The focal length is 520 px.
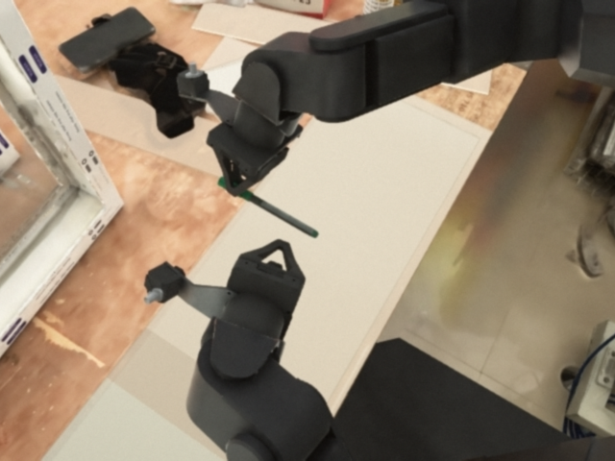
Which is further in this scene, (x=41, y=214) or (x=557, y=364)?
(x=557, y=364)

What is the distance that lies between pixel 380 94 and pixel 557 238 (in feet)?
4.877

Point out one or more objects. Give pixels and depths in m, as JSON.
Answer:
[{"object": "dark phone", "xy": [128, 28], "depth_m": 0.829}, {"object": "marker pen", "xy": [304, 228], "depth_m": 0.608}]

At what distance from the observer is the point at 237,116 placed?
0.538 m

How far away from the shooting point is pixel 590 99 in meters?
2.038

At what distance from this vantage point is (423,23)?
1.604 feet

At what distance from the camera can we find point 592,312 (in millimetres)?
1632

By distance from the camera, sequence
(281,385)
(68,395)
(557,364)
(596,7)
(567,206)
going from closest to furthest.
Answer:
(281,385) → (596,7) → (68,395) → (557,364) → (567,206)

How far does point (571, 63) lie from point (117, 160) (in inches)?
23.02

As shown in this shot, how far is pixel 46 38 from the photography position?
852 mm

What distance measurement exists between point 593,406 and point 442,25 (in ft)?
4.008

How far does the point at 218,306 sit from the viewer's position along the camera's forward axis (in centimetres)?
48.5

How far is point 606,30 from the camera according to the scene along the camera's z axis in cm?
41.7

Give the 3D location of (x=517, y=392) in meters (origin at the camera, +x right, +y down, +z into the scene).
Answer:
(0.609, 0.470, 1.510)

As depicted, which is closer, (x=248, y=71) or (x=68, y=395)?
(x=248, y=71)

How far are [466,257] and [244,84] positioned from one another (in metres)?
1.362

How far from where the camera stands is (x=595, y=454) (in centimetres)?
55.2

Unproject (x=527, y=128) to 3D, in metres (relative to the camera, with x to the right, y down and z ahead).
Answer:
(0.827, -0.386, 1.960)
